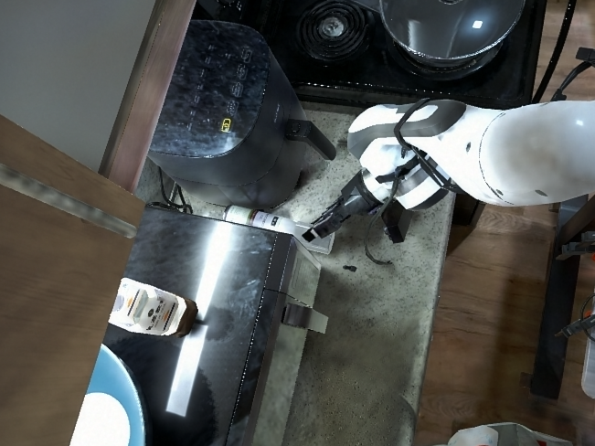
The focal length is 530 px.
<question>Estimate the distance that separates the spot at pixel (55, 384) and the glass pan lid near (413, 13). Report lengths in centimeters. Answer in a sentence.</question>
<answer>Measured point to point, the spot at pixel (55, 384) and the glass pan lid near (413, 13) are 89.4 cm apart.</answer>
<question>Depth reading at the spot at pixel (227, 40)? Report lengths in centimeters. Answer in a sentence.</question>
<answer>The camera sees the spot at pixel (227, 40) at a depth of 91.6 cm.</answer>
<question>Depth of the bottle near (150, 306) from the viewer? Report lengths in centimeters. Answer in a sentence.</question>
<answer>The bottle near (150, 306) is at a depth of 66.8 cm.</answer>
<question>checking depth order, the spot at pixel (146, 313) or the spot at pixel (281, 50) nearer the camera? Answer in a sentence.</question>
<answer>Of the spot at pixel (146, 313) and the spot at pixel (281, 50), nearest the camera position is the spot at pixel (146, 313).</answer>
<question>Which has the larger depth value, the spot at pixel (201, 297) or the glass pan lid near (413, 13)? Answer in a sentence.</question>
<answer>As for the spot at pixel (201, 297) and the glass pan lid near (413, 13), the farther away is the glass pan lid near (413, 13).</answer>
<question>Need the closer of the spot at pixel (60, 366) and the spot at pixel (505, 80) to the camera. Answer in a sentence.</question>
<answer>Depth-wise, of the spot at pixel (60, 366) and the spot at pixel (505, 80), the nearer is the spot at pixel (60, 366).</answer>
<question>What distance separates the spot at pixel (55, 384) from the camera? Report lengths in centimeters. Answer in a sentence.</question>
<answer>In this image, the depth of the spot at pixel (55, 384) is roughly 45.3 cm.</answer>
